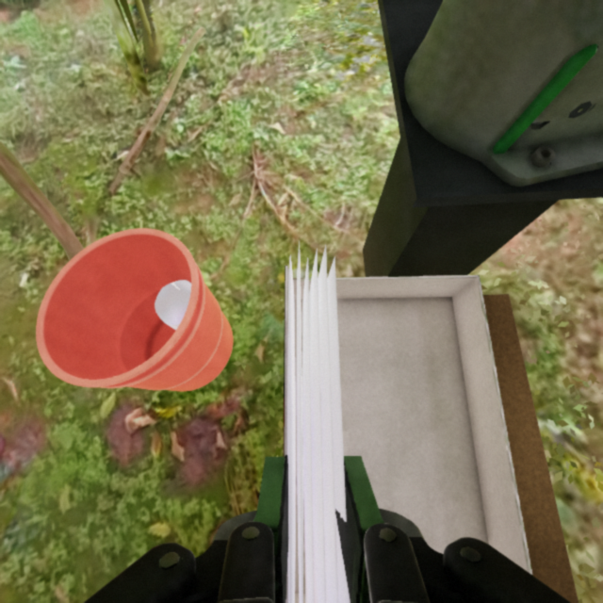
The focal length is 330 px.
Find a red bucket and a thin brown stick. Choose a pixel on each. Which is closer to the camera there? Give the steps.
Red bucket: pixel (110, 274), depth ~ 64.7 cm
Thin brown stick: pixel (176, 74), depth ~ 111.9 cm
Depths: 64.7 < 111.9
Closer to the camera: red bucket
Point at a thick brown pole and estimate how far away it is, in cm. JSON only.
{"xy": [30, 188], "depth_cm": 66.8}
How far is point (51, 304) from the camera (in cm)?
56.6
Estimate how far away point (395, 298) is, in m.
0.353
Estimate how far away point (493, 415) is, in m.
0.276
